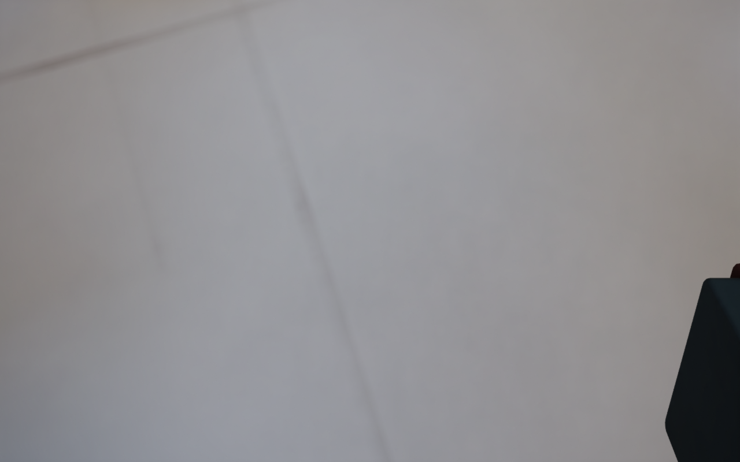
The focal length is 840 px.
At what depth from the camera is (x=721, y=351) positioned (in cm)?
7.2

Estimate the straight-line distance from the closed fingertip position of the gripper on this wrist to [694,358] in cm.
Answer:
4.2

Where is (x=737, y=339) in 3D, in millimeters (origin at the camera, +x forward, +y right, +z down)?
(69, 30, 9)

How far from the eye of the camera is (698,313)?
77 millimetres

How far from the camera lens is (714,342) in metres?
0.073

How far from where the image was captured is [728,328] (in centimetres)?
7.1

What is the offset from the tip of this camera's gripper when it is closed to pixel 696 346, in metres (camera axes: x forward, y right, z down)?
(-0.015, 0.039, 0.006)

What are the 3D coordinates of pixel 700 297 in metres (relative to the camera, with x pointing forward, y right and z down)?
(0.076, 0.030, 0.006)

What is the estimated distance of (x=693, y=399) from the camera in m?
0.078

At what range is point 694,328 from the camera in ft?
0.256

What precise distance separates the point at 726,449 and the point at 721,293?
1.3 cm

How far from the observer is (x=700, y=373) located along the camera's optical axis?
0.076m

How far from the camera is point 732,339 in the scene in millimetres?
70

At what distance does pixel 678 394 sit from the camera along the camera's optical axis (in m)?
0.082

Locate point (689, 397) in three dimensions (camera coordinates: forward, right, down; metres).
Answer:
(0.079, 0.030, 0.016)
